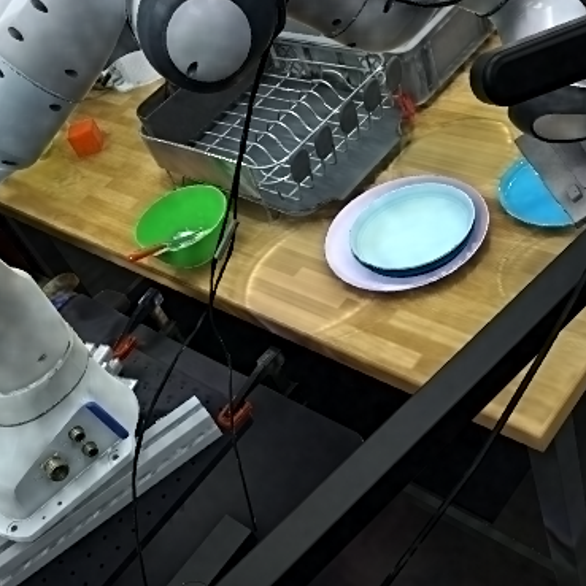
The dish rack at (321, 127) is at a depth of 1265 mm.
The light turquoise plate at (394, 240) is at a depth of 1222 mm.
The orange cube at (88, 140) is at a depth of 1704 mm.
